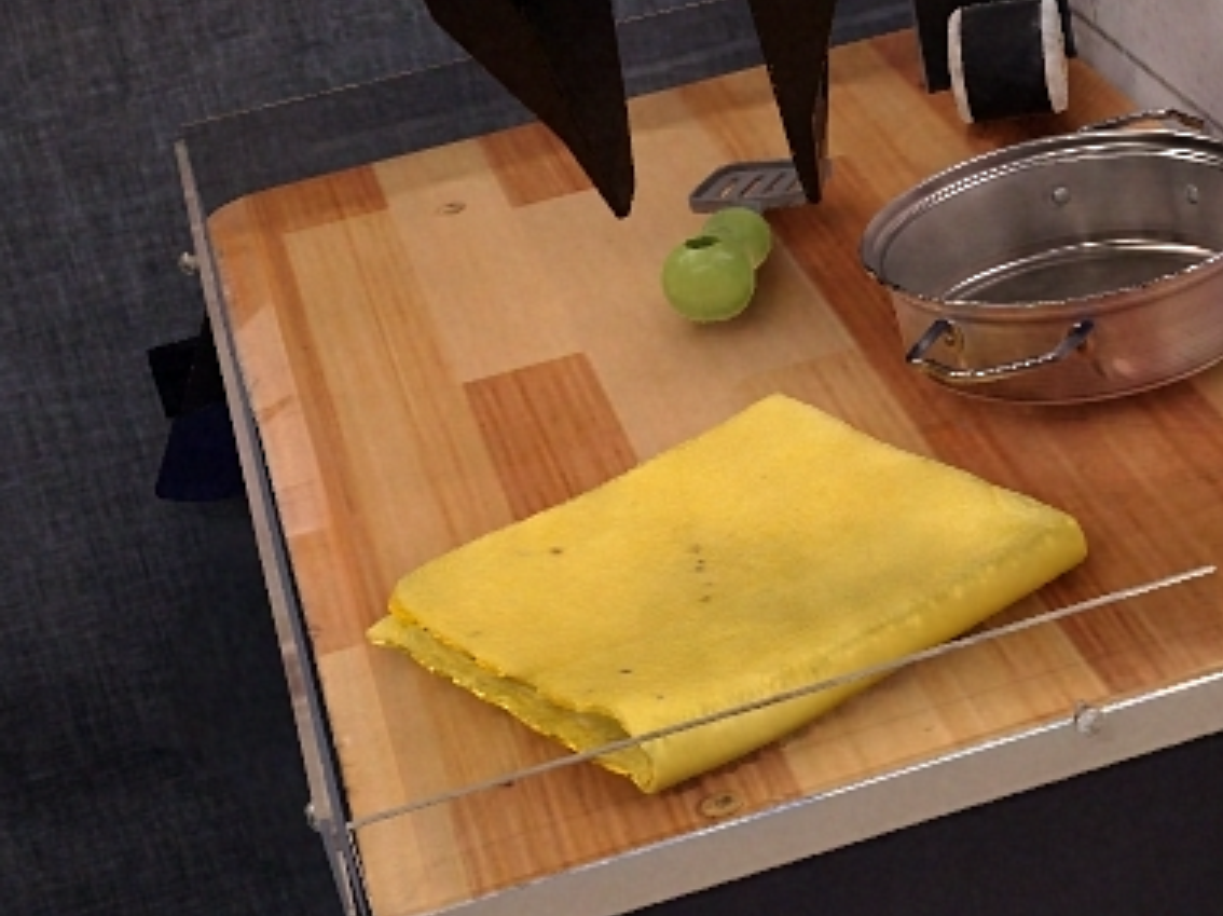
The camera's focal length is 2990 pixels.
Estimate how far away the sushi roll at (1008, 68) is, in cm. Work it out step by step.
Actual span ≈ 3.2 cm
Endpoints: (998, 3), (1016, 119)
Span in the image = √((1016 − 998)² + (119 − 3)²) = 117 px
Depth = focal length × actual span / span in the image = 2990 × 3.2 / 117 = 81.8 cm
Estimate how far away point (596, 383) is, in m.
0.701
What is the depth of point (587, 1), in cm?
71.6
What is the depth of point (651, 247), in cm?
77.1
